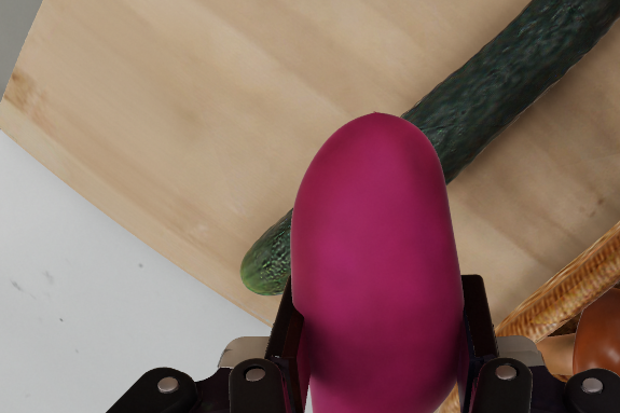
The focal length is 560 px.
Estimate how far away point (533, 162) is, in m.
0.276
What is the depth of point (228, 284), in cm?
31.3
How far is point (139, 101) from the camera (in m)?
0.269
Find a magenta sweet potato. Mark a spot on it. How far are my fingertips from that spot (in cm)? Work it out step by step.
Where the fingertips would meet: pixel (381, 299), depth ≈ 16.1 cm
Magenta sweet potato: pixel (354, 187), depth ≈ 12.4 cm
Forward = object depth - fingertip depth = 12.4 - 16.1 = -3.7 cm
Right of the fingertips ≈ -0.6 cm
Down from the fingertips ≈ -3.6 cm
Straight-line distance = √(forward² + right² + down²) = √((-3.7)² + (-0.6)² + (-3.6)²) = 5.2 cm
